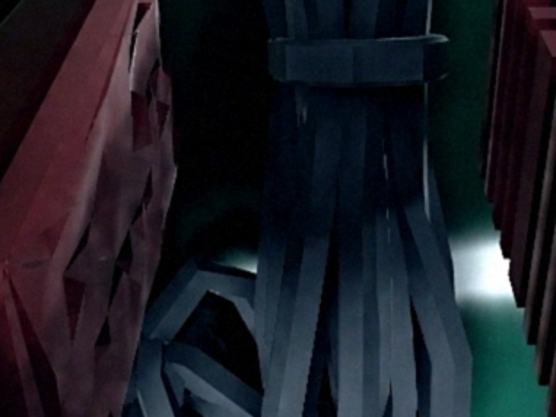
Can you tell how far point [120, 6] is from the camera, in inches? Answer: I'd say 2.5 inches.
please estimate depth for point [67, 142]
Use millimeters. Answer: 49 millimeters or so.
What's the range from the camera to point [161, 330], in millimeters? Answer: It's 95 millimeters away.
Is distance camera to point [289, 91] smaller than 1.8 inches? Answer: no
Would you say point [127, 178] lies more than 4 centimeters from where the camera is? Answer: yes
